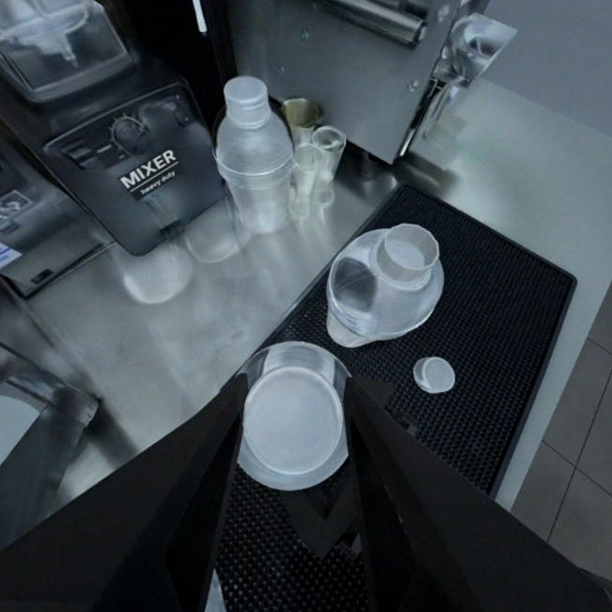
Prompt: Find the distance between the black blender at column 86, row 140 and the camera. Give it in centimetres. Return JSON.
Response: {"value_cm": 23.5}

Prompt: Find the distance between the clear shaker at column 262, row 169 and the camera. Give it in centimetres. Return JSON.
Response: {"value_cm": 26.6}

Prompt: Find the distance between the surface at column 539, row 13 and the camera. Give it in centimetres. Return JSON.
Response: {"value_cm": 68.5}

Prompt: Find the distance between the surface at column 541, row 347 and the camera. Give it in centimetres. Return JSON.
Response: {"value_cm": 35.5}

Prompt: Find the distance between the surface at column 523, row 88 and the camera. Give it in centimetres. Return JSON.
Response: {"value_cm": 55.7}

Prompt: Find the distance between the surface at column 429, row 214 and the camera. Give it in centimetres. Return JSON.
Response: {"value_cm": 41.3}

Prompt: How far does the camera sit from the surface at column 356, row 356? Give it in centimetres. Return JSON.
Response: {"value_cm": 33.6}

